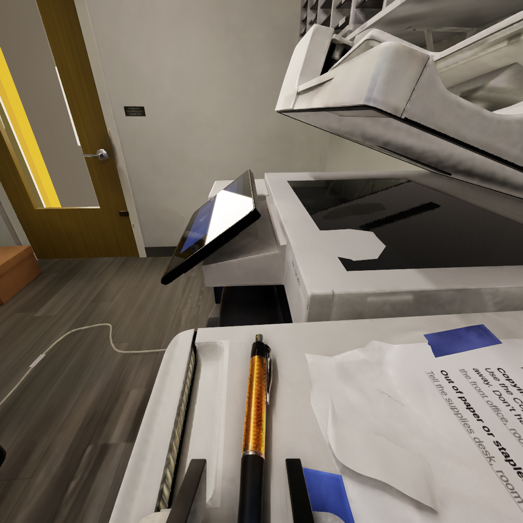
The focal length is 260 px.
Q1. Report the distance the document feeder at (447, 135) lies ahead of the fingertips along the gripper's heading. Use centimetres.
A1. roughly 4.3 centimetres

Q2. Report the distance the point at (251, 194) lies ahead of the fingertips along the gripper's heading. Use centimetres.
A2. roughly 25.8 centimetres

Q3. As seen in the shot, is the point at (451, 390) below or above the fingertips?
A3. above

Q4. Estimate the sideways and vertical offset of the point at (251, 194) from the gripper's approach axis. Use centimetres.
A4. left by 0.9 centimetres, up by 23.1 centimetres

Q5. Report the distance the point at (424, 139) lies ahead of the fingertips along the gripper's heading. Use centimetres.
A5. roughly 9.0 centimetres

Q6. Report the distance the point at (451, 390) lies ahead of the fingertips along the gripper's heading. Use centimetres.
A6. roughly 5.0 centimetres

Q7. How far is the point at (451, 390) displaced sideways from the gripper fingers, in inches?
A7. right by 5.3 inches

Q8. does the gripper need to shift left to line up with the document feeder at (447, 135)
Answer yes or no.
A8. no

